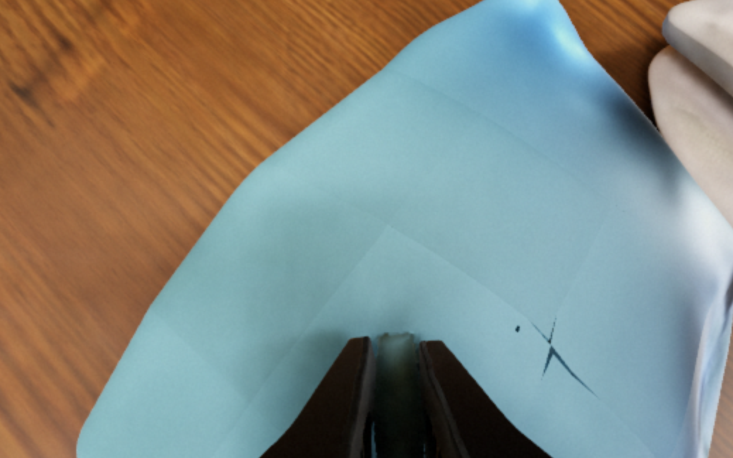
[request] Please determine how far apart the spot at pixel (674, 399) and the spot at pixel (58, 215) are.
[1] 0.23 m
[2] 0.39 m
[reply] 1
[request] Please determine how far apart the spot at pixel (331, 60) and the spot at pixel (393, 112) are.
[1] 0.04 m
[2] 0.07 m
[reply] 2
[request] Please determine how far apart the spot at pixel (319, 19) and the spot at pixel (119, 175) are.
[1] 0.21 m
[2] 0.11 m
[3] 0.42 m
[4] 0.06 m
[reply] 2
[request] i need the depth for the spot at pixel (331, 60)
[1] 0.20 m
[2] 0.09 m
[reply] 1
